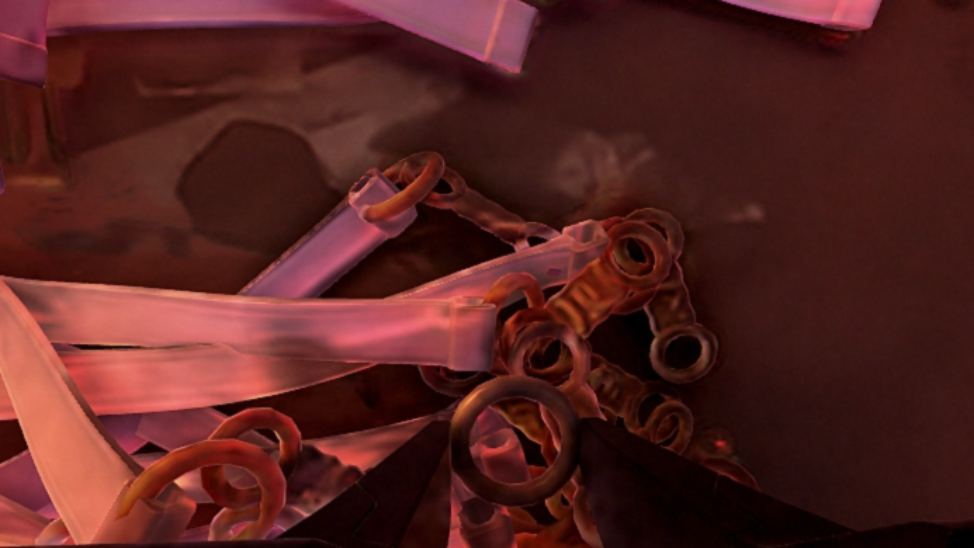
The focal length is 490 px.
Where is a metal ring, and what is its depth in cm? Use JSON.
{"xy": [569, 416], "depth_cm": 10.2}
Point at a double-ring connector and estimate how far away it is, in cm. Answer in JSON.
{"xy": [669, 297], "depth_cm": 15.0}
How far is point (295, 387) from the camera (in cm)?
13.0
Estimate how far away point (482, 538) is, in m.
0.105
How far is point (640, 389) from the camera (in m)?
0.160
